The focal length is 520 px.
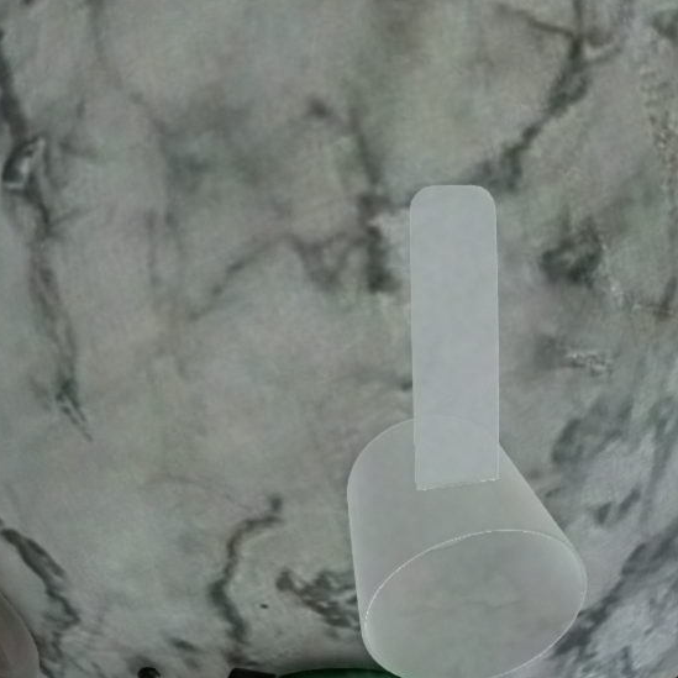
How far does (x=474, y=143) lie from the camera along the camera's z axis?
0.355 feet

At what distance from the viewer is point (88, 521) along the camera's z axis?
13.5cm

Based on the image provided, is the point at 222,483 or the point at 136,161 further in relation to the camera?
the point at 222,483

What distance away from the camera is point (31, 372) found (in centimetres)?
12.1

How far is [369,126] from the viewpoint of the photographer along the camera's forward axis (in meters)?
0.11

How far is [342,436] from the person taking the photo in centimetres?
12.9

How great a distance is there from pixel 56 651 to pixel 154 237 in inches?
6.36

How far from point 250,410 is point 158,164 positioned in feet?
0.20

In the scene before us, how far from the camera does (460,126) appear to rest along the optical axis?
0.11 meters

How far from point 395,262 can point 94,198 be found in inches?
2.87

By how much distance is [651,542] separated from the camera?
0.486ft

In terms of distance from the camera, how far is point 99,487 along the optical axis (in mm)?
132

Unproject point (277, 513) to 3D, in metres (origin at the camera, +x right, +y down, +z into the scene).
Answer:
(-0.018, 0.047, 0.135)

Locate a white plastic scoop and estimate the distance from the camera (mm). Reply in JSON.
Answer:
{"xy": [425, 565], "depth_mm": 133}

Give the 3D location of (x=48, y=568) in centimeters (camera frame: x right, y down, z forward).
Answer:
(-9.8, 7.3, 14.1)

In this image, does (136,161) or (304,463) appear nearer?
(136,161)

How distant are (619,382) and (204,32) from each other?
0.14 meters

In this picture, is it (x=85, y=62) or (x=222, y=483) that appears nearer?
(x=85, y=62)
